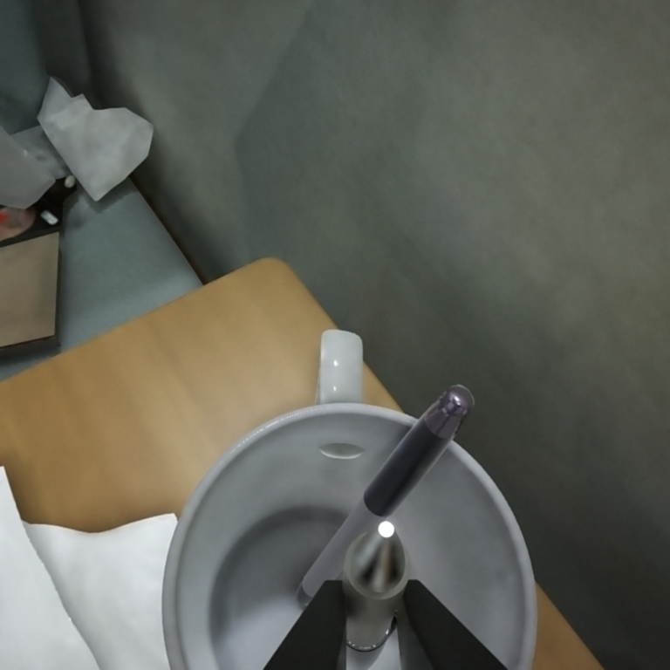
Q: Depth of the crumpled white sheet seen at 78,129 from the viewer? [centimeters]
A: Approx. 67.9 centimeters
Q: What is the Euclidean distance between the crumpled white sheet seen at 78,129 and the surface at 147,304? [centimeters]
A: Approx. 23.8 centimeters
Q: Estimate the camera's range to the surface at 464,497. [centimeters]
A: Approx. 16.4 centimeters
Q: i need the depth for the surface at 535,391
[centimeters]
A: Approx. 35.3 centimeters
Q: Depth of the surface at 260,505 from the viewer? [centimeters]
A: Approx. 21.9 centimeters
